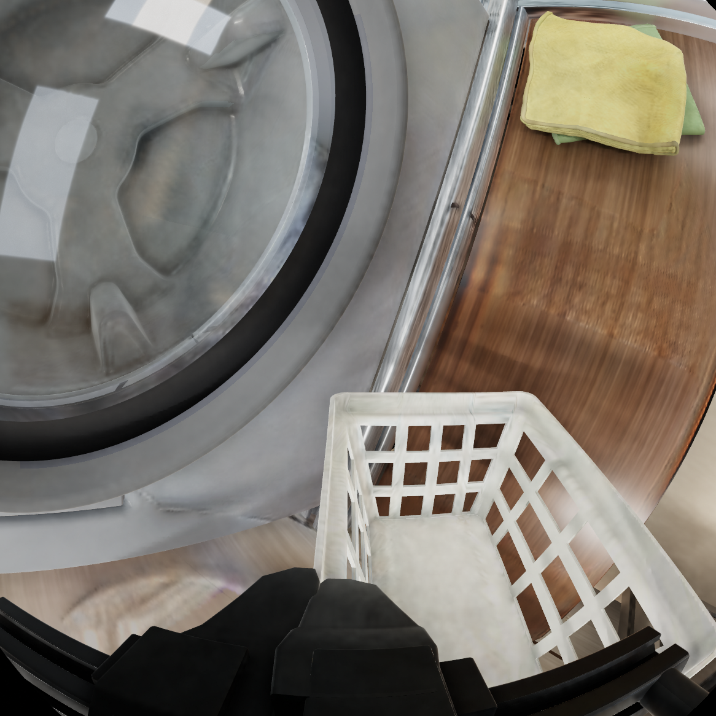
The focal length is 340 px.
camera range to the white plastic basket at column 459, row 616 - 4.2 inches.
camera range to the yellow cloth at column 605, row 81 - 4.6 inches.
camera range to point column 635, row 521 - 3.0 inches.
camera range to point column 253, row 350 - 5.0 inches.
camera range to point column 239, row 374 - 4.5 inches.
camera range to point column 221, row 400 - 4.4 inches.
